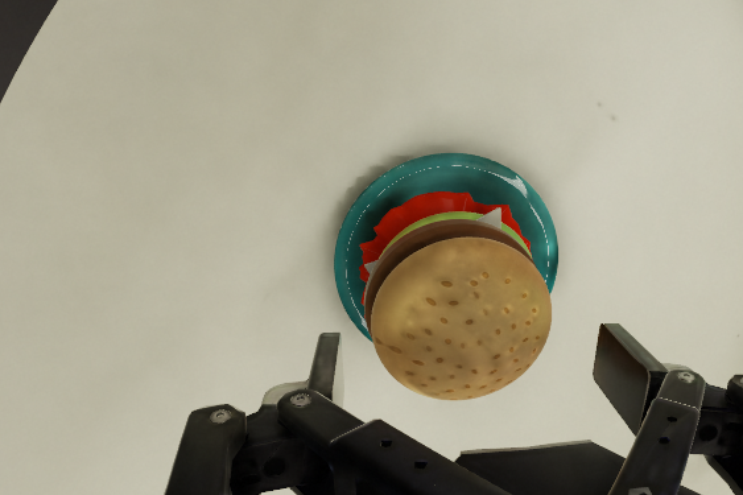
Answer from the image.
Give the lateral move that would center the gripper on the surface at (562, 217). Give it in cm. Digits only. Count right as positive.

+5.5

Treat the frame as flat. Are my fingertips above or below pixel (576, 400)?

above

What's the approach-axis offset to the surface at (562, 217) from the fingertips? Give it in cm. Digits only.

6.1

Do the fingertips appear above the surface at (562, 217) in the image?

no

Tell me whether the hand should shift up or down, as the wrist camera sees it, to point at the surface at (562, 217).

up

